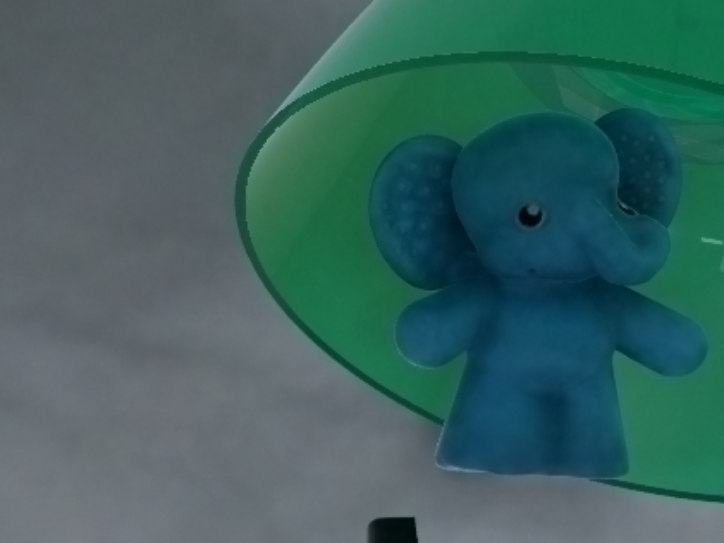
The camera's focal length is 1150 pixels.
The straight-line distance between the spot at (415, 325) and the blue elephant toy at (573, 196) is 5 cm.
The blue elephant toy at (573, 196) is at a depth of 26 cm.
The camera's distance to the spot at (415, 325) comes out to 25 cm.
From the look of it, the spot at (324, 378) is 29 cm from the camera.
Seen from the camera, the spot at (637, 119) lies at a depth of 28 cm.
